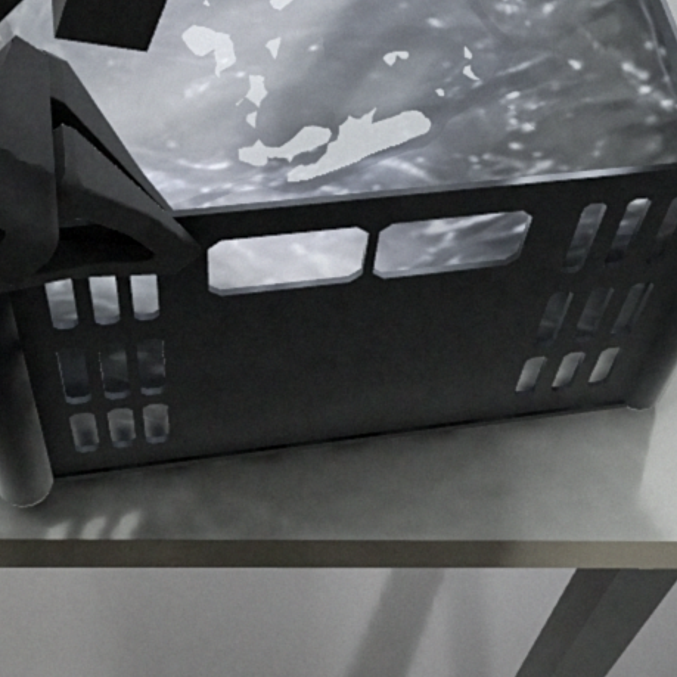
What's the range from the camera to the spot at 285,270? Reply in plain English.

About 19.6 in.

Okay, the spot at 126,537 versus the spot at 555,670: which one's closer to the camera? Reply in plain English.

Going with the spot at 126,537.

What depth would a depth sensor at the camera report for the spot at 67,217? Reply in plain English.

Around 14.7 in.

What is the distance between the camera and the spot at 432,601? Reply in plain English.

About 58.8 in.

